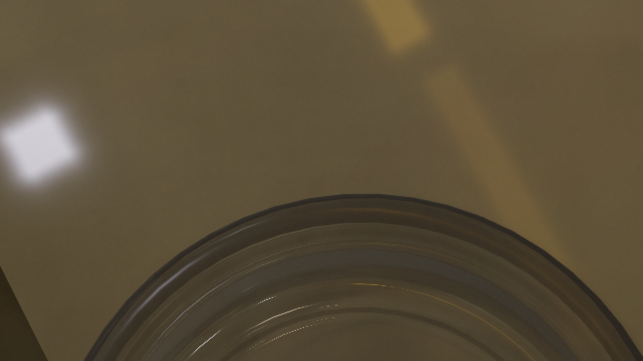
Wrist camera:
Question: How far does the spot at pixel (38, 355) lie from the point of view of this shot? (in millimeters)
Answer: approx. 252 mm

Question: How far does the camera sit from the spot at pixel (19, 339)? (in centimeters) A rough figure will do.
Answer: approx. 25 cm

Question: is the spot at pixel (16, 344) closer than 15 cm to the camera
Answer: no

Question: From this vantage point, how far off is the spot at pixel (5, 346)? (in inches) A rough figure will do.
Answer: approx. 10 in

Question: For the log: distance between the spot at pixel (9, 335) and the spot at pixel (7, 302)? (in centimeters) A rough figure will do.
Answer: approx. 1 cm

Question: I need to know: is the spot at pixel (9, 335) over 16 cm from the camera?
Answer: yes

